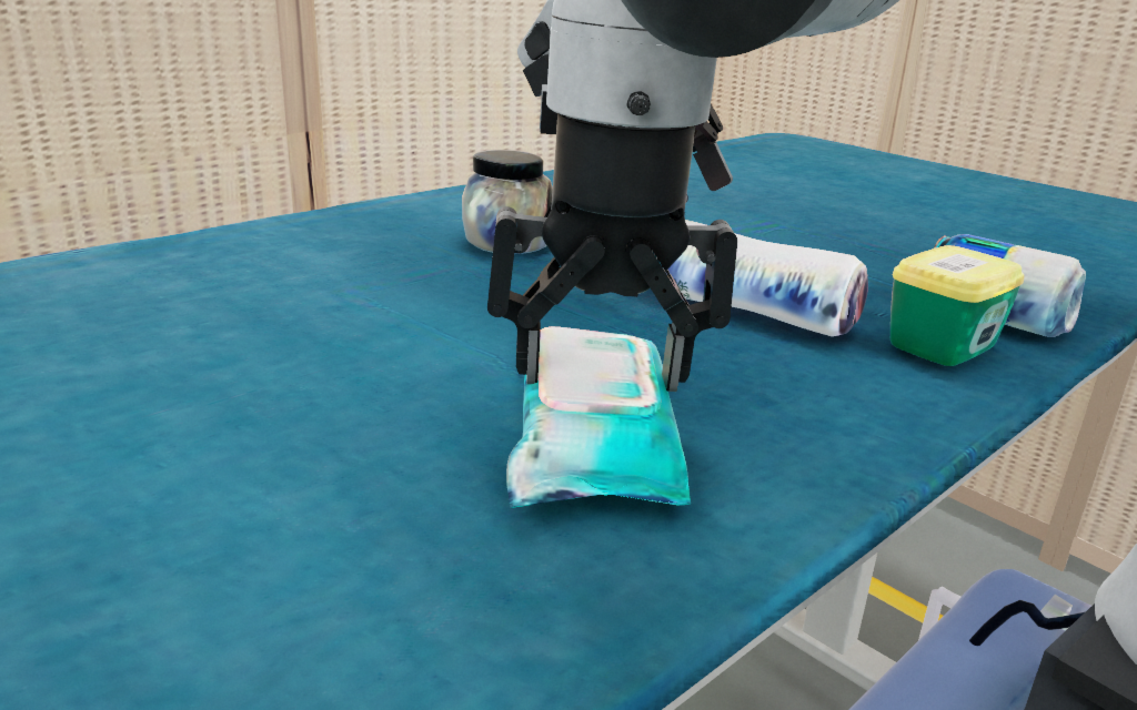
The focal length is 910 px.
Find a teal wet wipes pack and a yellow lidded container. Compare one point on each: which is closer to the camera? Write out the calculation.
Teal wet wipes pack: pixel (619, 439), depth ≈ 49.7 cm
Yellow lidded container: pixel (961, 286), depth ≈ 66.0 cm
Comparison: 49.7 < 66.0
Closer to the camera: teal wet wipes pack
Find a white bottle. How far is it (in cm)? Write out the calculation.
Position in the image: (808, 304)
Edge pixels: (790, 323), (804, 247)
Apparent size = √((804 − 790)² + (323 − 247)²) = 77 px
Actual size ≈ 6.2 cm
Distance from the camera = focal length × actual size ÷ apparent size = 910 × 6.2 ÷ 77 = 73.3 cm
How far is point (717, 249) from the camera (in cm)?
51.6
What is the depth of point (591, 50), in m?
0.444
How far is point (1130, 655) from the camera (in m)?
0.397
